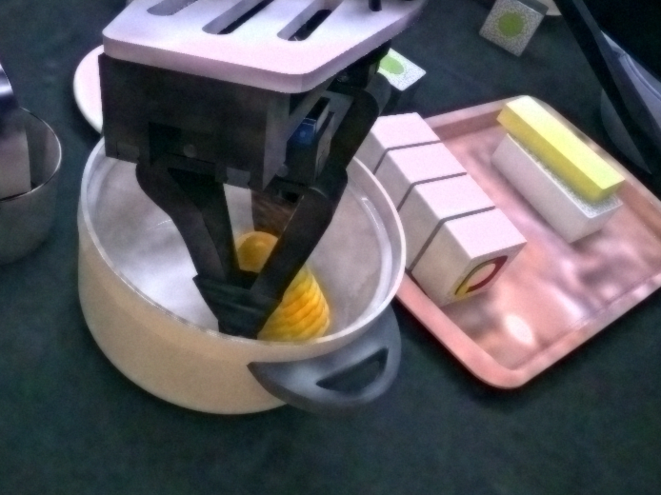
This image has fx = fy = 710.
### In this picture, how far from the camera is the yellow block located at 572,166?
From the lens, the yellow block located at 572,166 is about 38.5 cm away.

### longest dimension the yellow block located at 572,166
The physical length of the yellow block located at 572,166 comes to roughly 7.7 cm.

